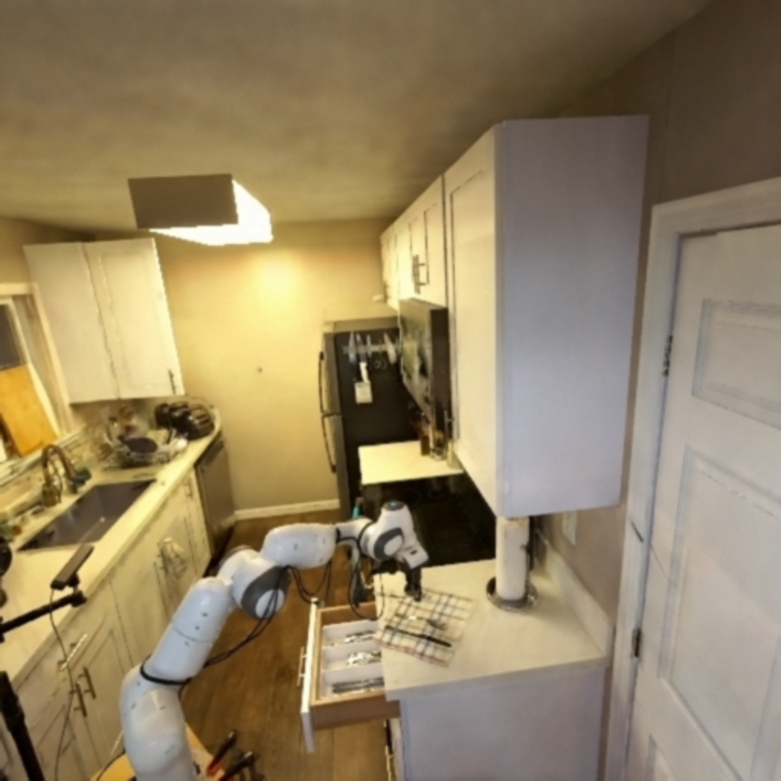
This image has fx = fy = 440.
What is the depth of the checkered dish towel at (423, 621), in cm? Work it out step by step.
Real span ≈ 25.2 cm
Edge pixels: (390, 610), (463, 634)
Span in pixels = √((463 − 390)² + (634 − 610)²) = 77 px
Depth = focal length × real span / span in pixels = 440 × 25.2 / 77 = 144.0 cm
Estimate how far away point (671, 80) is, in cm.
85.9
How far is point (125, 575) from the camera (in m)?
2.02
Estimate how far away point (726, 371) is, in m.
0.79
